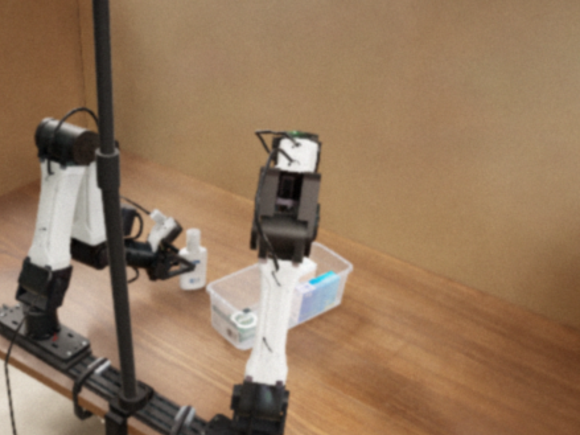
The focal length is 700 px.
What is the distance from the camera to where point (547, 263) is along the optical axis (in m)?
1.562

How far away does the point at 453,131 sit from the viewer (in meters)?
1.558

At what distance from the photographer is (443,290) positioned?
165.9cm

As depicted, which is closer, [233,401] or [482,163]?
[233,401]

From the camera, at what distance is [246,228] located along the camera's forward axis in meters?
1.813

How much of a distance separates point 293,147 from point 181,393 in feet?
1.645

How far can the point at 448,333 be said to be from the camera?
1.516 m

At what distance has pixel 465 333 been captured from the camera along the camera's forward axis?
1.523m

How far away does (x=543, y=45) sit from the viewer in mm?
1400

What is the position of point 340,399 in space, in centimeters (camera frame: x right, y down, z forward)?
(9.5, 34.4, 130.6)

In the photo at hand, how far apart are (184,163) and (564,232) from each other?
1041mm

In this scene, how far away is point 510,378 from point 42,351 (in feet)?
3.026

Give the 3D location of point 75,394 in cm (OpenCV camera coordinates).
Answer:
(-39.1, 32.3, 124.2)

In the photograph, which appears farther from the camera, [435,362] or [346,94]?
[346,94]

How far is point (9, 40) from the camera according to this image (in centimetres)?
170.9

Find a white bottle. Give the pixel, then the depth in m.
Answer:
(196, 282), 1.548 m

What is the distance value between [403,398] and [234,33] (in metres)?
0.976

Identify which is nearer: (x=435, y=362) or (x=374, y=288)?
(x=435, y=362)
